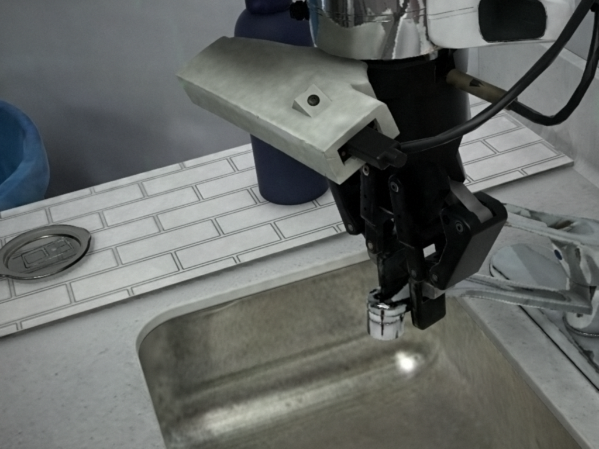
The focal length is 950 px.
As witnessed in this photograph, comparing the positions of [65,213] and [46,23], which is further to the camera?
[46,23]

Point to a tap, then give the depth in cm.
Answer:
[578,263], 66.0 cm

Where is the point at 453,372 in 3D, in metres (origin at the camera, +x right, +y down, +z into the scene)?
(0.144, 0.139, 0.892)

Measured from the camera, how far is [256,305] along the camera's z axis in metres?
0.856

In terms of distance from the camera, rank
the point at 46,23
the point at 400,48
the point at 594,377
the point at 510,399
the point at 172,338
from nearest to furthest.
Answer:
the point at 400,48 < the point at 594,377 < the point at 510,399 < the point at 172,338 < the point at 46,23

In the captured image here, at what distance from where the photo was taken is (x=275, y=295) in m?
0.857

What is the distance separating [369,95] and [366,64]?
1.47 inches

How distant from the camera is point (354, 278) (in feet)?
2.881

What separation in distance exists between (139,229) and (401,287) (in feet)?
1.395

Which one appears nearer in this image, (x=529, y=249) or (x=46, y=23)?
(x=529, y=249)

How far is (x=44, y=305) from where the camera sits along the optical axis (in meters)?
0.839

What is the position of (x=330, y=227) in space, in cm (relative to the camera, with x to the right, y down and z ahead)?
(2.9, 0.2, 89.1)

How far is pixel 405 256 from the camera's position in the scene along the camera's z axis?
0.577 metres

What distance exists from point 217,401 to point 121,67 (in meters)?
0.675

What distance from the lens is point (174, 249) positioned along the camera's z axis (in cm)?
89.0

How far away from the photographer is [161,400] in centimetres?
87.0

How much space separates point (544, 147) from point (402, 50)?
0.560m

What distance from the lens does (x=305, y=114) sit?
0.413 meters
